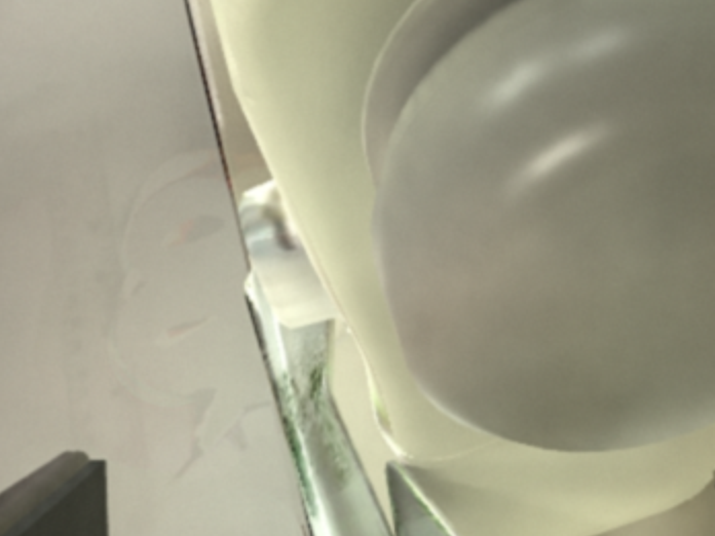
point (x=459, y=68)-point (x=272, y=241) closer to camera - point (x=459, y=68)
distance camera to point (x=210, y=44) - 55.0 cm
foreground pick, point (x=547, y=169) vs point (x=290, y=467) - point (x=547, y=169)
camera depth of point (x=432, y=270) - 18.0 cm
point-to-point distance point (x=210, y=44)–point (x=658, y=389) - 37.8 cm
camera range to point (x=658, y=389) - 20.5 cm
